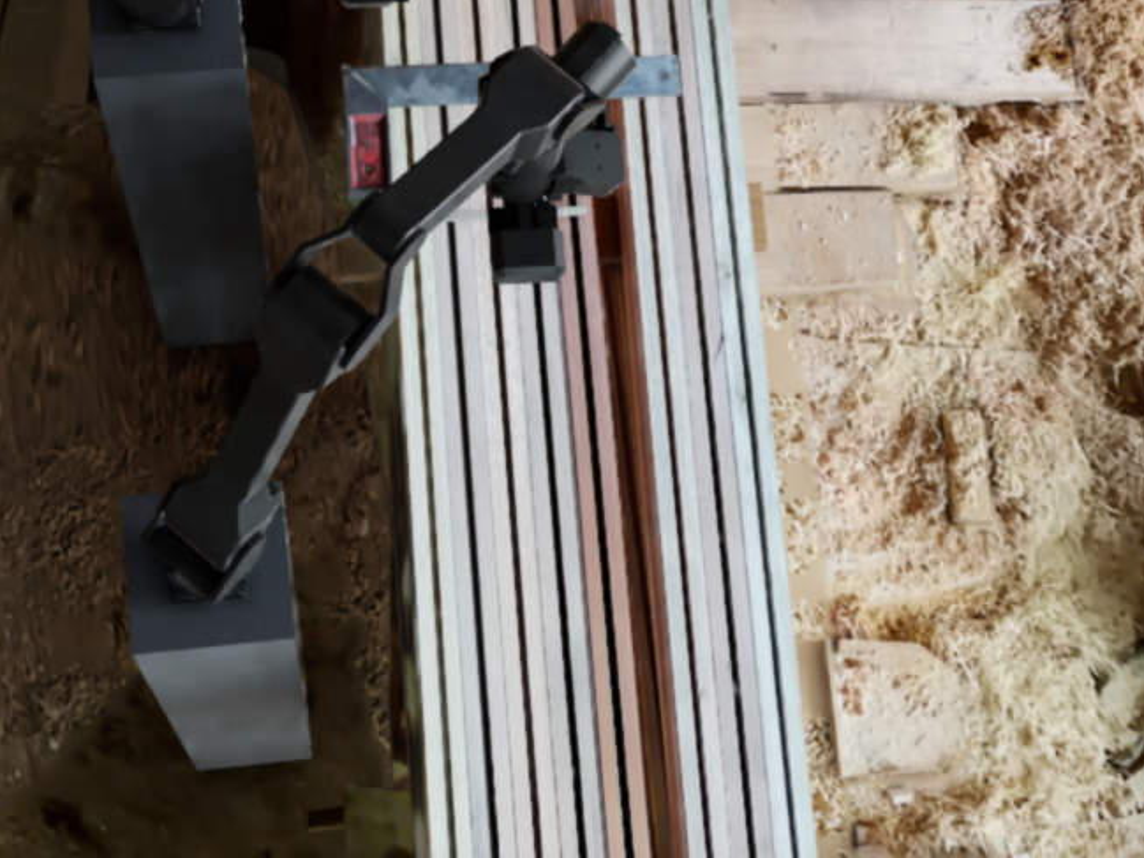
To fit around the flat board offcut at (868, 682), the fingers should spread thirteen centimetres.
